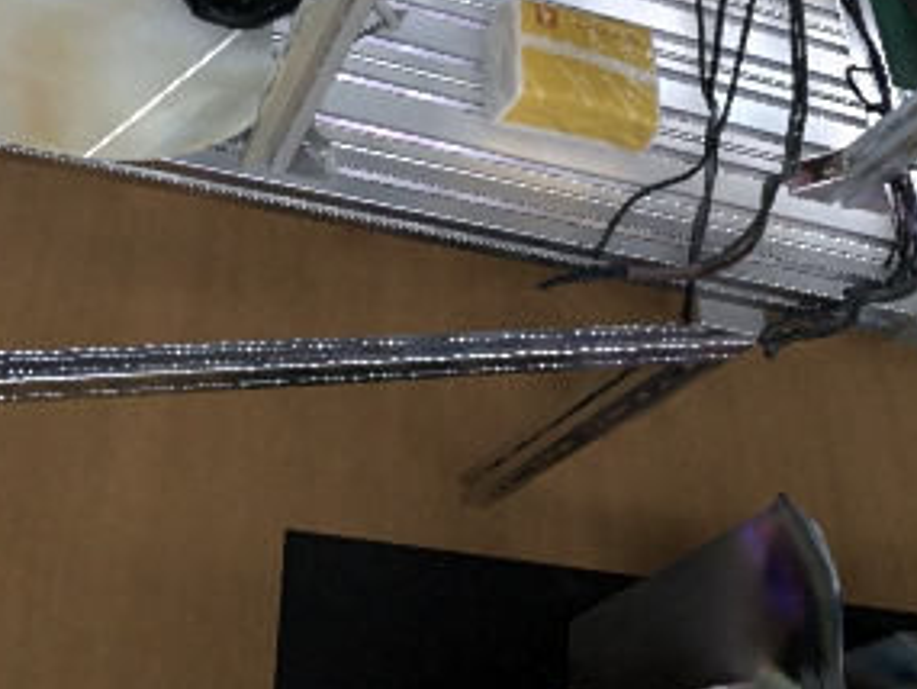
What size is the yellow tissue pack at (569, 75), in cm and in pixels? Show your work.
Physical size ≈ 13.3 cm
Edges: (479, 56), (659, 95)
Apparent size = √((659 - 479)² + (95 - 56)²) = 184 px
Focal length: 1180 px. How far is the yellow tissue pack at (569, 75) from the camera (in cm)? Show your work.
Depth = focal length · physical size / apparent size = 1180 · 13.3 / 184 = 85.3 cm
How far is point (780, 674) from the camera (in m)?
1.086
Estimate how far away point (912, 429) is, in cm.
184.7
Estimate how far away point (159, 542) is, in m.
1.363
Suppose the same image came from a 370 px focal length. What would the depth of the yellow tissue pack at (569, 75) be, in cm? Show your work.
Depth = focal length · physical size / apparent size = 370 · 13.3 / 184 = 26.7 cm
